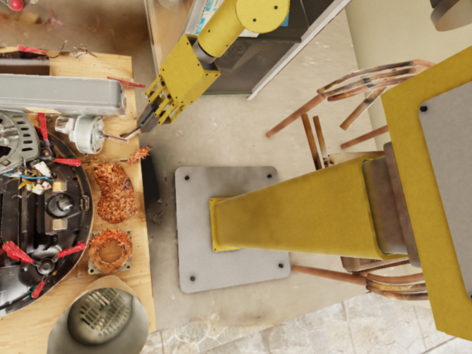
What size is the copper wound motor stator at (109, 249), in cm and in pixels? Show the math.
Actual size ≈ 7.8 cm
Opposite edges: (109, 229), (111, 273)
Size in the image = √((111 - 109)² + (273 - 229)²) = 44 px
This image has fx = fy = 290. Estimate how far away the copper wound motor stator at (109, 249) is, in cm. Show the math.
Depth = focal length · actual size / size in the image = 290 · 7.8 / 44 = 51.4 cm
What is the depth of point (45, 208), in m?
0.508
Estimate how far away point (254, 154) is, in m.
1.263
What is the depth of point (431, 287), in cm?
35.0
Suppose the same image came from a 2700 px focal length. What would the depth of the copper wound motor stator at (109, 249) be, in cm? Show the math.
Depth = focal length · actual size / size in the image = 2700 · 7.8 / 44 = 478.6 cm
